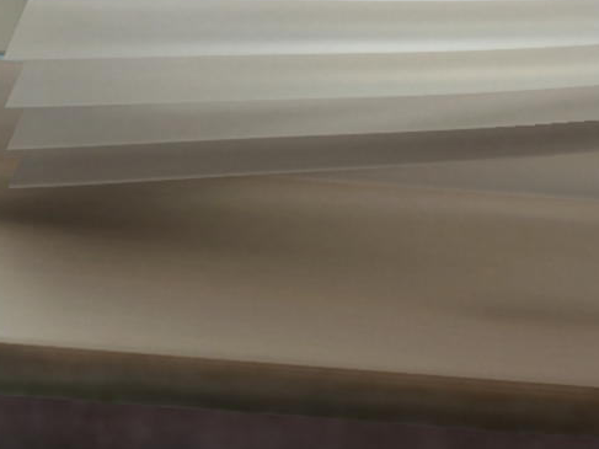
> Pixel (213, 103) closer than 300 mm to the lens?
No
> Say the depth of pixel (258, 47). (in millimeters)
Around 403 mm
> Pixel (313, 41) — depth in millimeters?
Around 404 mm
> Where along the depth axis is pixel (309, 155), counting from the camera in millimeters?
Around 422 mm
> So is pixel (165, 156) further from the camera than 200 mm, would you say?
Yes
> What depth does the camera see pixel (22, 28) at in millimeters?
Around 417 mm
